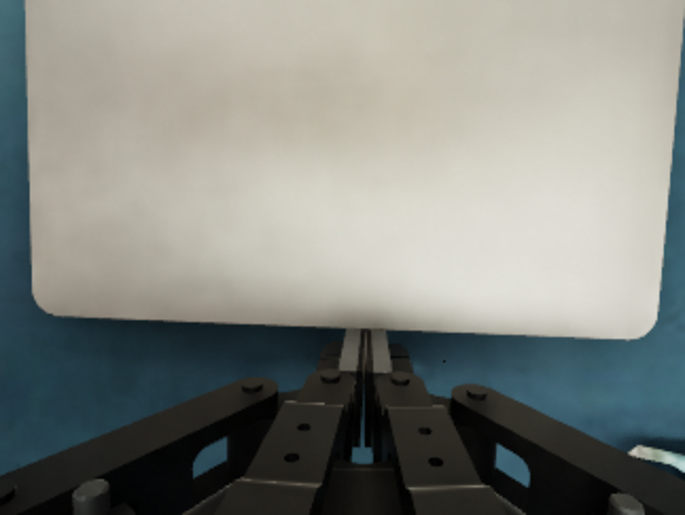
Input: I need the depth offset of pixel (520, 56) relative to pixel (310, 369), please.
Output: Around -43 mm
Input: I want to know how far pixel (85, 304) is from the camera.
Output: Around 161 mm
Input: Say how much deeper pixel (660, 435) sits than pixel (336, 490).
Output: Around 94 mm
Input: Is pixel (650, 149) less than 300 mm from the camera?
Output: Yep
